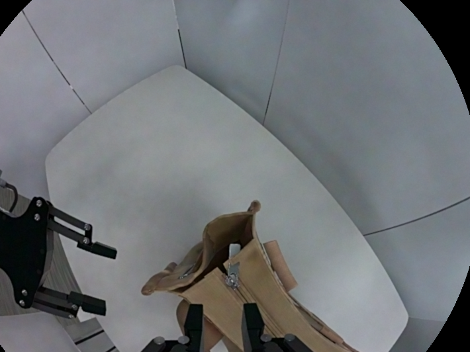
Prompt: How far left or right should I steer the arm to line up with the surface at (x=251, y=25), in mm? Number only. Positive means left.
Response: -68

Prompt: Aligning with the surface at (x=44, y=201). Lateral correction? Vertical correction, in mm? Number only. Count left and up as positive.
Response: (+127, +60)

Prompt: lateral delta fingertips to the surface at (x=198, y=290)
Give it in mm. Number only. Positive means left.
Response: +18

Prompt: In the approach direction, what's the distance between the fingertips and the surface at (x=251, y=25), in mm? Number only.
Response: 193

Prompt: Please tell me if, in the camera image, the end effector must shift up or down to be aimed at the surface at (x=251, y=25).
Response: up

Prompt: Forward distance along the approach axis, fingertips to the surface at (x=198, y=290), in mm? Number only.
Response: 45

